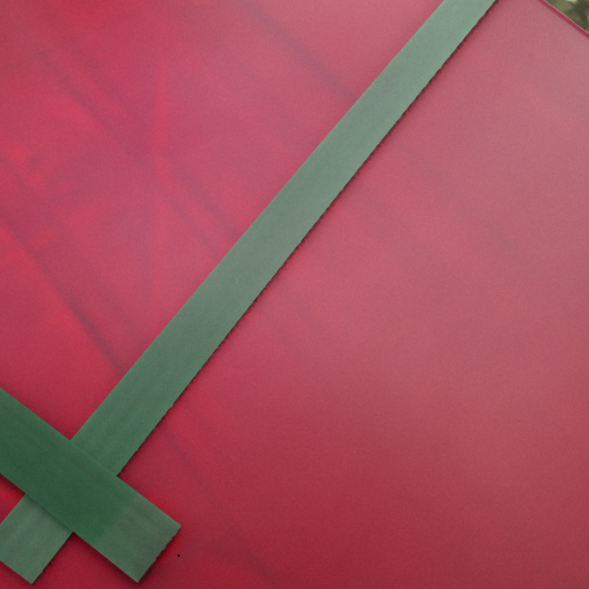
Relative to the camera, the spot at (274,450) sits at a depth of 0.178 m.
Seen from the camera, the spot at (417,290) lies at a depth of 0.200 m.
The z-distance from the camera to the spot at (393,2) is 0.255 m.
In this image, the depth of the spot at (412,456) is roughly 0.178 m.
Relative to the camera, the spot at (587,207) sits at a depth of 0.215 m.
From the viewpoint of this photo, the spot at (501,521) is 0.170 m away.
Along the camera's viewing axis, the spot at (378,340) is 0.192 m out.
